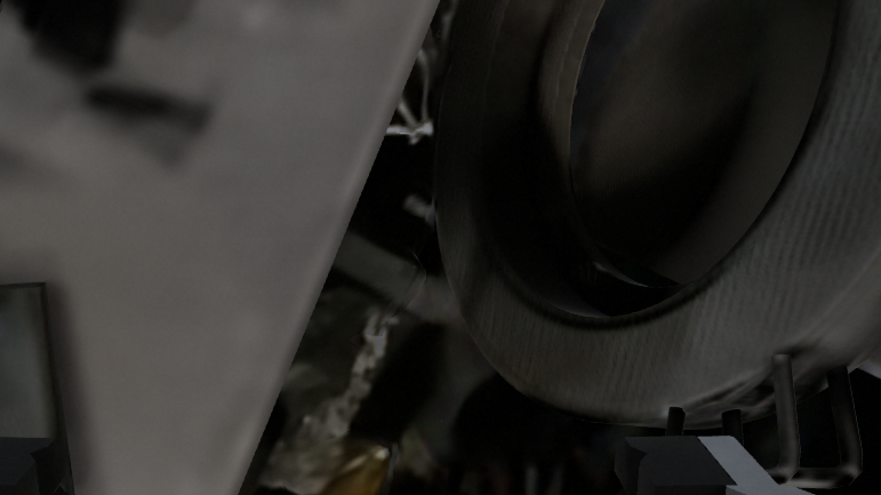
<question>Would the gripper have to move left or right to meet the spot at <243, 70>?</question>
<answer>left</answer>
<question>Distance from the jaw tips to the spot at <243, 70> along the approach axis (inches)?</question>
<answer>4.9 in</answer>
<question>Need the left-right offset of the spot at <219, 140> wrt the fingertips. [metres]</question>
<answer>0.036 m to the left</answer>
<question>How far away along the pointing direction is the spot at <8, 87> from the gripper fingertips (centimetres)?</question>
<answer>11.8 cm</answer>
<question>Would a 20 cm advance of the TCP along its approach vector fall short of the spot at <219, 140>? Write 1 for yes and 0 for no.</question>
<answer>0</answer>
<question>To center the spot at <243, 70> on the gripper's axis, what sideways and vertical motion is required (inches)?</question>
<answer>1.2 in to the left; 2.1 in up</answer>
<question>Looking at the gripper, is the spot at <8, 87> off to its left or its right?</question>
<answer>left</answer>
